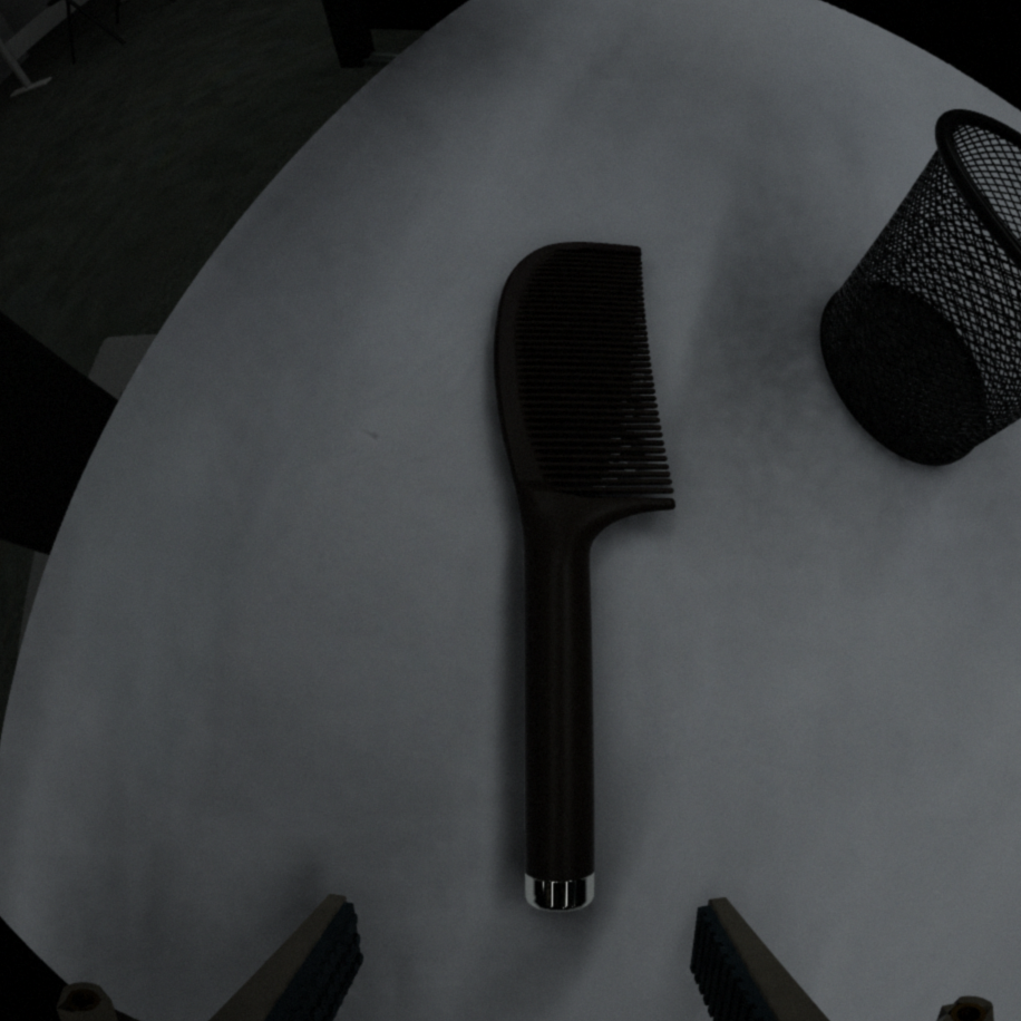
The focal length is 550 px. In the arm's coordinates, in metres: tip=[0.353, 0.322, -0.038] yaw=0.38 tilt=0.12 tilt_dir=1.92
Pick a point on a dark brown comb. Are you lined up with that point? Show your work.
Dark brown comb: at (538, 343)
Going straight down, the gripper lands at: (528, 900)
Gap right in the image ≈ 0.003 m
Gap up in the image ≈ 0.165 m
Image right, in the arm's axes = (cos(yaw), sin(yaw)) = (cos(0.38), sin(0.38)) = (0.929, 0.371)
Image up, in the arm's axes = (-sin(yaw), cos(yaw)) = (-0.371, 0.929)
Move = gap right * image right + gap up * image up = 0.003 * (0.929, 0.371) + 0.165 * (-0.371, 0.929) = (-0.058, 0.154) m
Target = tip + move = (0.353, 0.322) + (-0.058, 0.154) = (0.295, 0.476) m
Length of the move = sqrt((-0.058)^2 + 0.154^2) = 0.165 m
Lined up (within 0.02 m)? 0.165 >= 0.02, so no
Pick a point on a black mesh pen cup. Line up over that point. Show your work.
Black mesh pen cup: at (867, 334)
Going straight down, the gripper lands at: (528, 900)
Gap right in the image ≈ 0.133 m
Gap up in the image ≈ 0.183 m
Image right, in the arm's axes = (cos(yaw), sin(yaw)) = (cos(0.38), sin(0.38)) = (0.929, 0.371)
Image up, in the arm's axes = (-sin(yaw), cos(yaw)) = (-0.371, 0.929)
Move = gap right * image right + gap up * image up = 0.133 * (0.929, 0.371) + 0.183 * (-0.371, 0.929) = (0.056, 0.219) m
Target = tip + move = (0.353, 0.322) + (0.056, 0.219) = (0.409, 0.541) m
Length of the move = sqrt(0.056^2 + 0.219^2) = 0.226 m
Lined up to begin with (within 0.02 m)? 0.226 >= 0.02, so no
